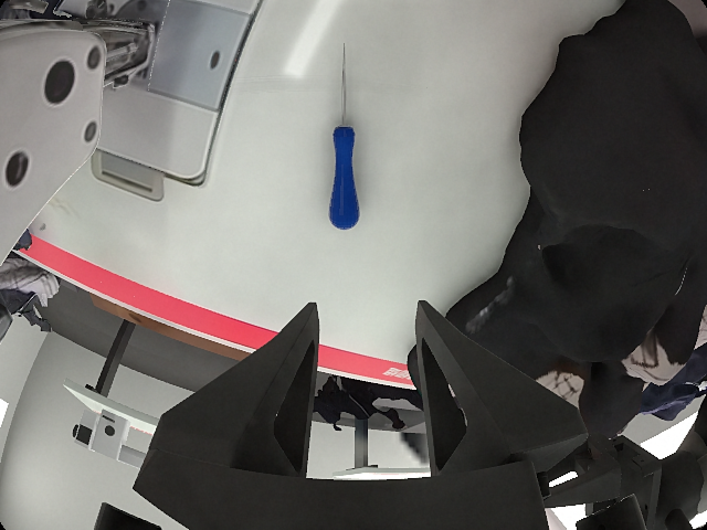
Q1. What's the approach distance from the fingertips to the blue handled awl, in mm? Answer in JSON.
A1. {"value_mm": 85}

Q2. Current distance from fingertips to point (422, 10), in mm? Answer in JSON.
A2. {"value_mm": 156}

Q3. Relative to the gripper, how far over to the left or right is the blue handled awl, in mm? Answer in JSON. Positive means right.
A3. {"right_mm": -12}

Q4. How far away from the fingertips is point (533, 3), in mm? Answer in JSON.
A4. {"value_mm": 191}

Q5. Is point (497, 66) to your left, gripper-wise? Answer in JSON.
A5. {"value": false}

